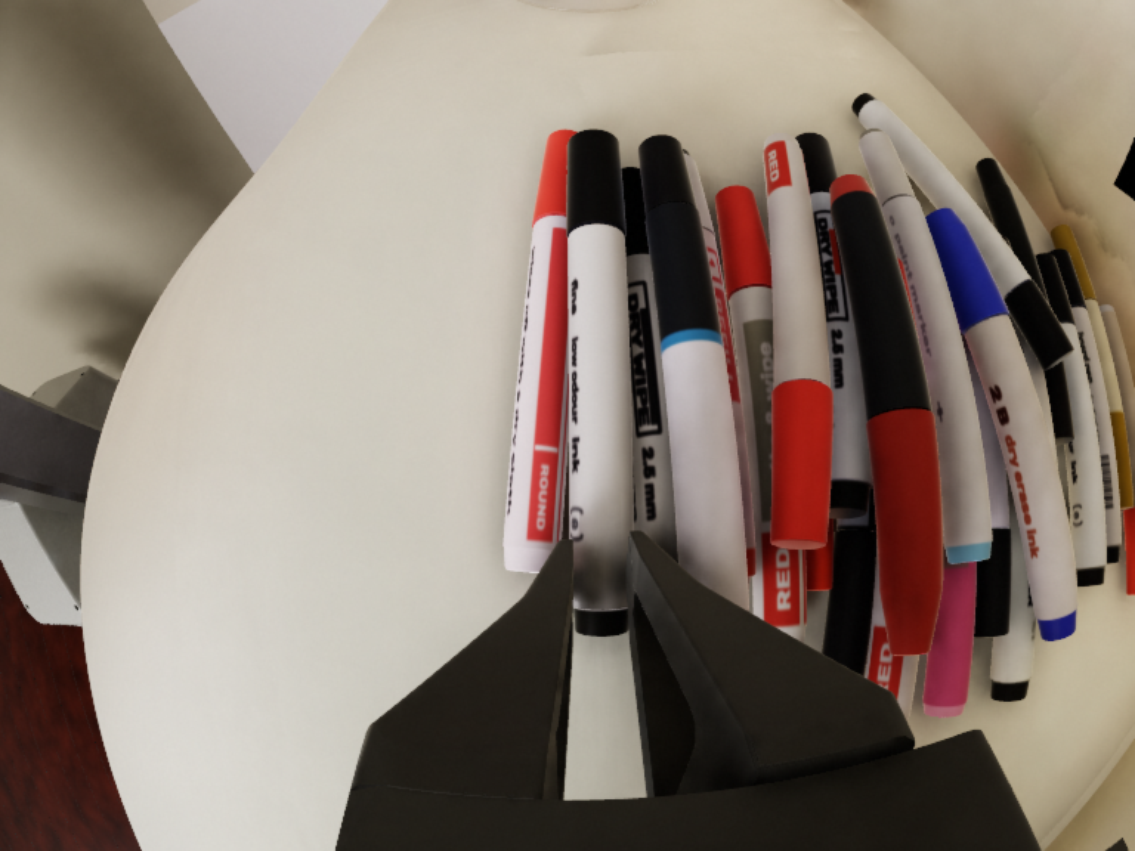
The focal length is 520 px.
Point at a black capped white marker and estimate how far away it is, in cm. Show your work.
Location: (602, 427)
Opposite edges: (569, 430), (632, 430)
Size in pixels = 632 - 569 = 63 px
Actual size ≈ 1.5 cm
Depth = focal length · actual size / size in pixels = 520 · 1.5 / 63 = 12.4 cm
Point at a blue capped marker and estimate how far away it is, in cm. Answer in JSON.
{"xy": [1010, 423], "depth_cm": 11.8}
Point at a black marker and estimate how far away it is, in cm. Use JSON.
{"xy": [862, 266], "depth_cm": 12.2}
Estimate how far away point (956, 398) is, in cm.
11.9
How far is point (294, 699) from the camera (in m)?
0.122
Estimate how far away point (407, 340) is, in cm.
15.1
